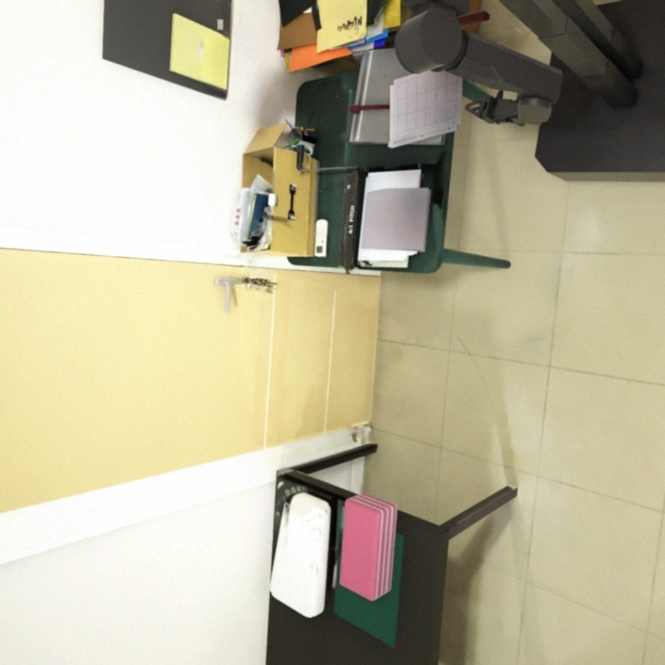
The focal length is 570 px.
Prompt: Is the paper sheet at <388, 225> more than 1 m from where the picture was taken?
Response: yes

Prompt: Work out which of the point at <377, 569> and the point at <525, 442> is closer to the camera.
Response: point at <377, 569>

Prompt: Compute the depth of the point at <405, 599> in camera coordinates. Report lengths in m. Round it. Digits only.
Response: 2.1

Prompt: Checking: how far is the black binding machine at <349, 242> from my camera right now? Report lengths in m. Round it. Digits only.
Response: 2.1

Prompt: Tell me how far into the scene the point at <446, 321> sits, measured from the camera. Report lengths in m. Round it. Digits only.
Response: 2.8

